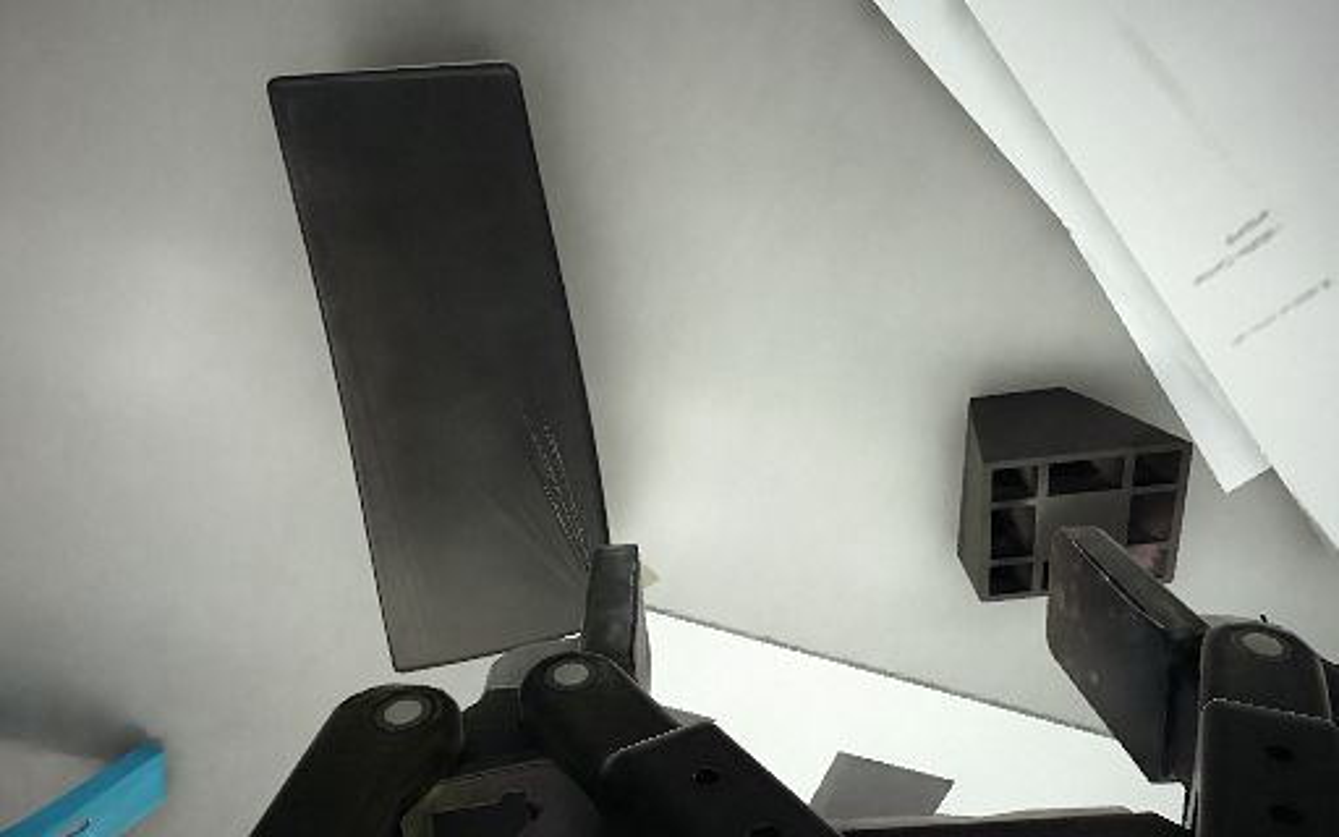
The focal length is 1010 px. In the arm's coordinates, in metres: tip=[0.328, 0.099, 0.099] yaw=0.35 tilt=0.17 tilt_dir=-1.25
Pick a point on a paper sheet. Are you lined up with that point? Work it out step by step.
Paper sheet: at (1018, 121)
Where the gripper would land: (767, 356)
Error right in the picture ≈ 0.057 m
Error up in the picture ≈ 0.057 m
Picture right, in the arm's axes = (cos(yaw), sin(yaw)) = (cos(0.35), sin(0.35)) = (0.939, 0.343)
Picture up, in the arm's axes = (-sin(yaw), cos(yaw)) = (-0.343, 0.939)
Move = error right × picture right + error up × picture up = 0.057 × (0.939, 0.343) + 0.057 × (-0.343, 0.939) = (0.034, 0.073) m
Target = tip + move = (0.328, 0.099) + (0.034, 0.073) = (0.362, 0.172) m
Length of the move = √(0.034² + 0.073²) = 0.081 m
Lined up (within 0.02 m)? 0.081 ≥ 0.02, so no
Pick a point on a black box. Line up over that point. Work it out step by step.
Black box: at (472, 393)
Where the gripper would land: (767, 356)
Error right in the picture ≈ -0.066 m
Error up in the picture ≈ 0.014 m (measured parallel to the ground, though from here the point appears below the landing spot)
Picture right, in the arm's axes = (cos(yaw), sin(yaw)) = (cos(0.35), sin(0.35)) = (0.939, 0.343)
Picture up, in the arm's axes = (-sin(yaw), cos(yaw)) = (-0.343, 0.939)
Move = error right × picture right + error up × picture up = -0.066 × (0.939, 0.343) + 0.014 × (-0.343, 0.939) = (-0.067, -0.009) m
Target = tip + move = (0.328, 0.099) + (-0.067, -0.009) = (0.261, 0.090) m
Length of the move = √((-0.067)² + (-0.009)²) = 0.068 m
Lined up already (within 0.02 m)? 0.068 ≥ 0.02, so no
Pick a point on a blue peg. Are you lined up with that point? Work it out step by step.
Blue peg: at (118, 793)
Where the gripper would land: (767, 356)
Error right in the picture ≈ -0.190 m
Error up in the picture ≈ -0.123 m
Picture right, in the arm's axes = (cos(yaw), sin(yaw)) = (cos(0.35), sin(0.35)) = (0.939, 0.343)
Picture up, in the arm's axes = (-sin(yaw), cos(yaw)) = (-0.343, 0.939)
Move = error right × picture right + error up × picture up = -0.190 × (0.939, 0.343) + (-0.123) × (-0.343, 0.939) = (-0.136, -0.181) m
Target = tip + move = (0.328, 0.099) + (-0.136, -0.181) = (0.192, -0.082) m
Length of the move = √((-0.136)² + (-0.181)²) = 0.226 m
Lined up (within 0.02 m)? 0.226 ≥ 0.02, so no
